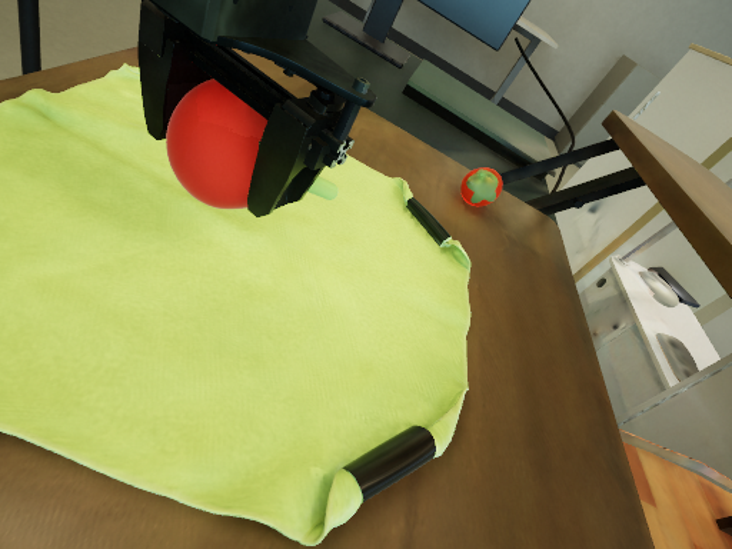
Depth estimate for the red toy strawberry @ column 478, row 185, please. Write numbers in words.
sixteen inches
what is distance of the long grey-green slab @ column 528, row 146 to the camera
Write numbers in words.
thirty-six inches
Estimate the distance from the camera to the red toy radish @ column 209, row 110. Write numbers in words.
six inches
the depth at the spot at pixel column 412, row 498? Write numbers in words.
seven inches
Next: the spot at pixel column 149, row 411 or the spot at pixel column 0, row 193, which is closer to the camera?
the spot at pixel column 149, row 411
What's the distance from my viewpoint to the spot at pixel column 503, row 210? Write numbers in words.
eighteen inches
